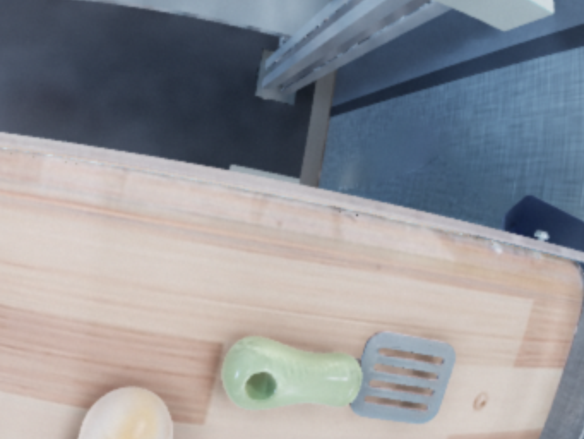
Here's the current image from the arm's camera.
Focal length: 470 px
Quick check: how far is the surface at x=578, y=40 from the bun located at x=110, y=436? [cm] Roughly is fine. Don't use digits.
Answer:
Thirty-one centimetres.
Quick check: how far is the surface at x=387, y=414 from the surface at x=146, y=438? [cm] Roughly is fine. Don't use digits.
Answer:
Nine centimetres.
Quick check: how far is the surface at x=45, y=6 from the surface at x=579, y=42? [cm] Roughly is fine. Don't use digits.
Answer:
Sixty-five centimetres.
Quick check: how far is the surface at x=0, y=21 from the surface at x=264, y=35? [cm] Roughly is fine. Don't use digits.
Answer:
Thirty-nine centimetres.
